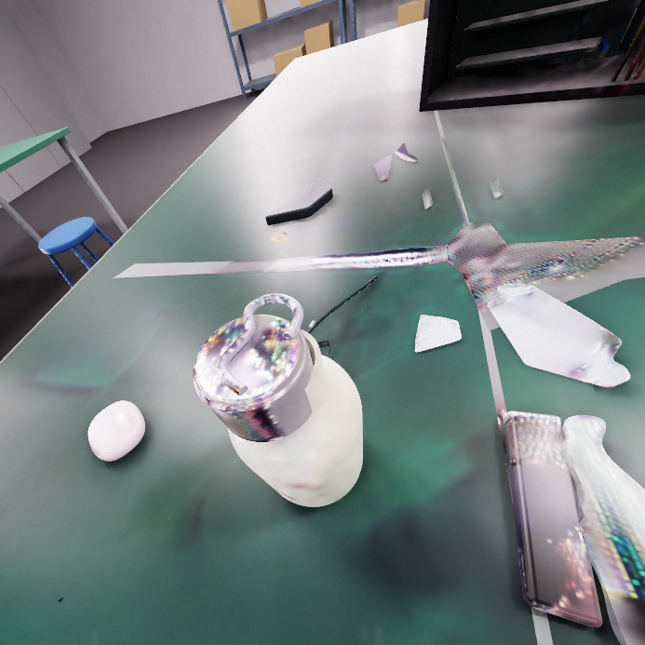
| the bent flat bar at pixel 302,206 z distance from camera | 468 millimetres |
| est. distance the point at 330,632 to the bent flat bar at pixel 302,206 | 478 millimetres |
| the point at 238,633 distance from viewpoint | 131 millimetres |
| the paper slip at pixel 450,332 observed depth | 273 millimetres |
